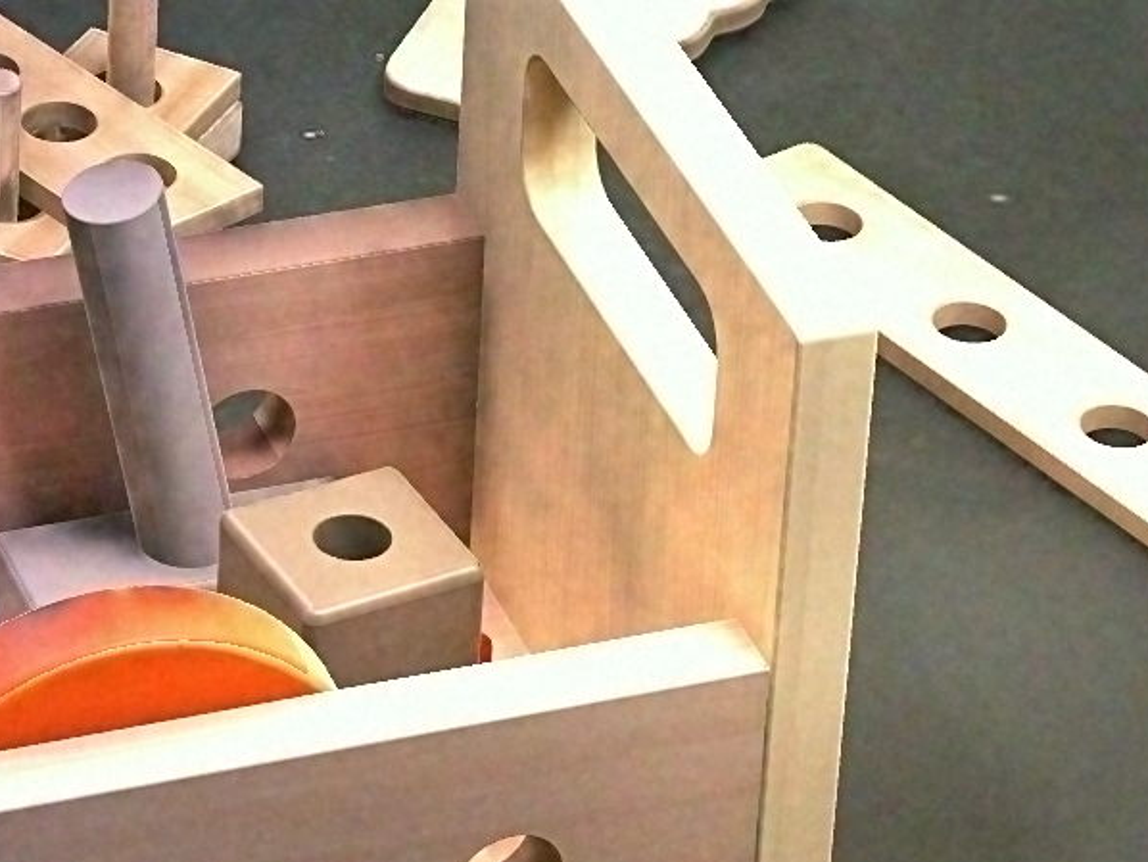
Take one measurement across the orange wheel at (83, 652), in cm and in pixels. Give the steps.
Real size ~ 1.9 cm
Edges: (73, 595), (98, 732)
Size in pixels = sqrt((98 - 73)**2 + (732 - 595)**2) = 139 px
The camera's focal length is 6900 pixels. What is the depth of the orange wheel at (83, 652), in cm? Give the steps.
Distance from the camera = focal length * real size / size in pixels = 6900 * 1.9 / 139 = 94.3 cm
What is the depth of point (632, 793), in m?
0.949
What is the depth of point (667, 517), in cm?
97.4
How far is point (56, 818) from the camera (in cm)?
91.1
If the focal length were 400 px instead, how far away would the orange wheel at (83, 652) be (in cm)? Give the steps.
Distance from the camera = focal length * real size / size in pixels = 400 * 1.9 / 139 = 5.5 cm
